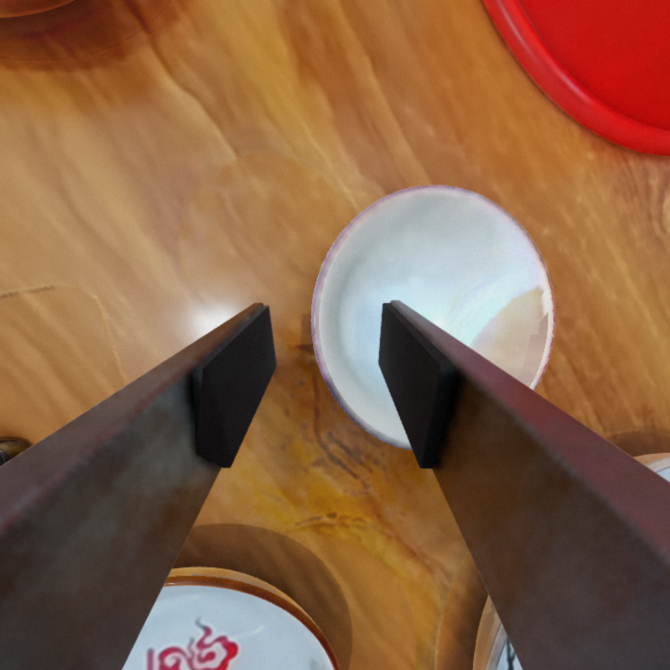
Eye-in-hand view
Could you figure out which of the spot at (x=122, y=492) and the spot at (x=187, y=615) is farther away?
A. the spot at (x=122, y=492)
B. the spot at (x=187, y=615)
B.
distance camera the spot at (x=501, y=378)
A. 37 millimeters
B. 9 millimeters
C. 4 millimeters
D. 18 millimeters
A.
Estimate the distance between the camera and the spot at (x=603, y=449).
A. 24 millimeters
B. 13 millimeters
A.
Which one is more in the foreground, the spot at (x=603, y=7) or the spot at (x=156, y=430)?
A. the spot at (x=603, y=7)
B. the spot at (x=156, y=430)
B.
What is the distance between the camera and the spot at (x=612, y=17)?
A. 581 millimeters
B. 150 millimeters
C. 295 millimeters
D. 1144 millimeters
B.
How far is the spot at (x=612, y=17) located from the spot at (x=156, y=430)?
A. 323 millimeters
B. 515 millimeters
A.
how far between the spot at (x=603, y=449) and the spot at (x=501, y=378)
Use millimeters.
14 millimeters
